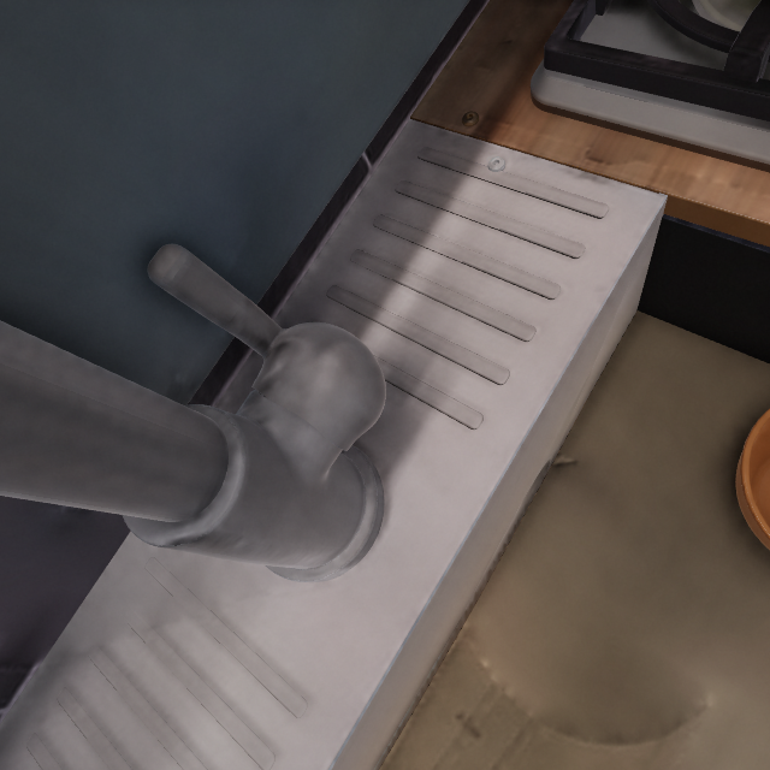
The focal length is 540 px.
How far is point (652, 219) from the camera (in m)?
0.193
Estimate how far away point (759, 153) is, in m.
0.181
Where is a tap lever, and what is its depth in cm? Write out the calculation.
Position in the image: (324, 356)
Edge pixels: (152, 258), (380, 414)
Apparent size = √((380 − 152)² + (414 − 258)²) = 276 px
Actual size ≈ 6.9 cm
Depth = focal length × actual size / apparent size = 540 × 6.9 / 276 = 13.5 cm
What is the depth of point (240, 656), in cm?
18.4
